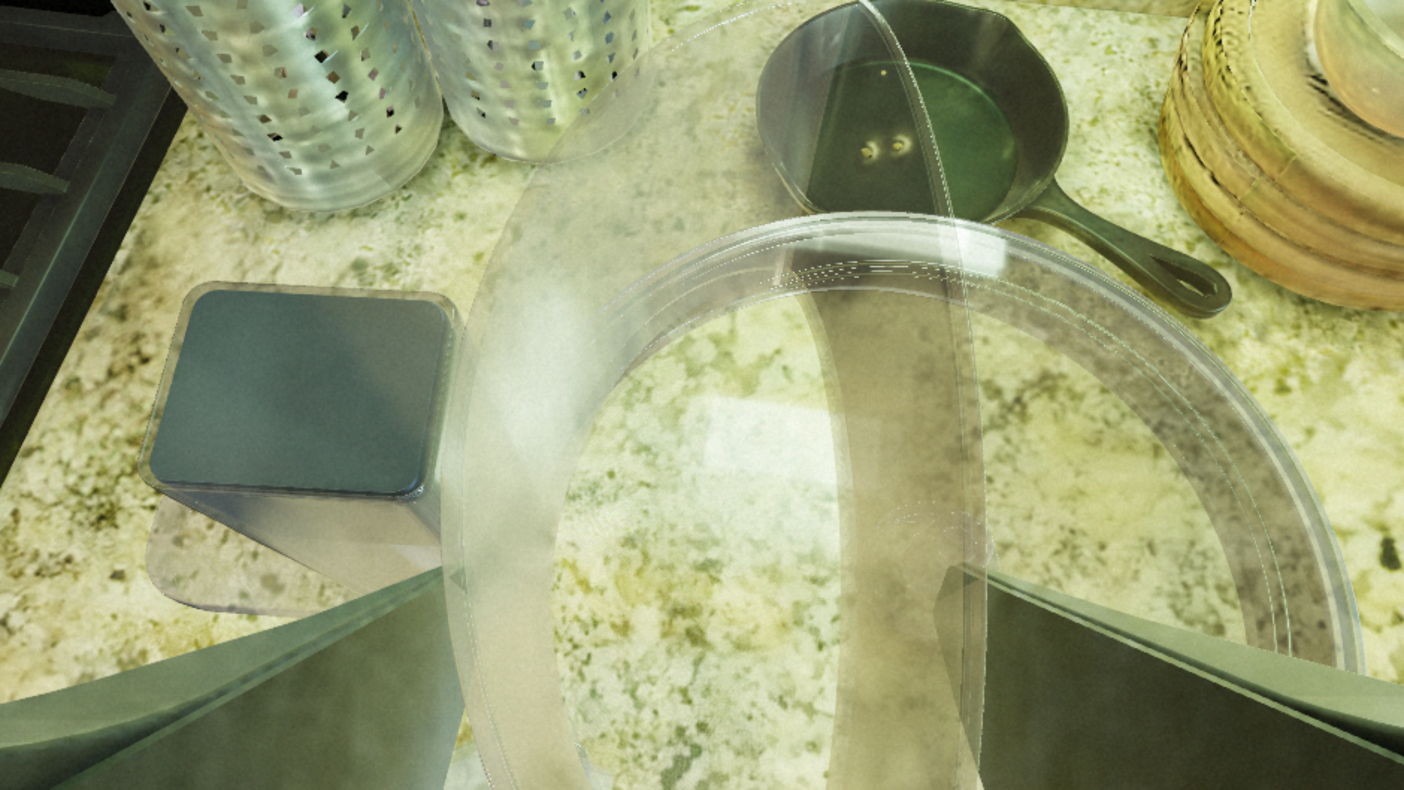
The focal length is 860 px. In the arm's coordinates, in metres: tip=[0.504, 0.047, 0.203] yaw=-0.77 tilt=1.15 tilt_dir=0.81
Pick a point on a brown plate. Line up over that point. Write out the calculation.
Brown plate: pixel (1339, 278)
Spot straight below the gripper: (699, 730)
Offset right in the picture: about 0.298 m
Offset up in the picture: about 0.198 m
Picture right, in the arm's axes = (cos(yaw), sin(yaw)) = (cos(-0.77), sin(-0.77)) = (0.718, -0.696)
Picture up, in the arm's axes = (-sin(yaw), cos(yaw)) = (0.696, 0.718)
Move = offset right * picture right + offset up * picture up = 0.298 * (0.718, -0.696) + 0.198 * (0.696, 0.718) = (0.352, -0.065) m
New position = tip + move = (0.504, 0.047) + (0.352, -0.065) = (0.856, -0.018) m
Length of the move = sqrt(0.352^2 + (-0.065)^2) = 0.358 m
Lined up to begin with (within 0.02 m)? 0.358 >= 0.02, so no
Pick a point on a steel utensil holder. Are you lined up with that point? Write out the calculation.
Steel utensil holder: pixel (317, 138)
Spot straight below the gripper: (699, 730)
Offset right in the picture: about -0.180 m
Offset up in the picture: about 0.266 m
Picture right, in the arm's axes = (cos(yaw), sin(yaw)) = (cos(-0.77), sin(-0.77)) = (0.718, -0.696)
Picture up, in the arm's axes = (-sin(yaw), cos(yaw)) = (0.696, 0.718)
Move = offset right * picture right + offset up * picture up = -0.180 * (0.718, -0.696) + 0.266 * (0.696, 0.718) = (0.056, 0.316) m
New position = tip + move = (0.504, 0.047) + (0.056, 0.316) = (0.560, 0.363) m
Length of the move = sqrt(0.056^2 + 0.316^2) = 0.321 m
Lined up (within 0.02 m)? 0.321 >= 0.02, so no
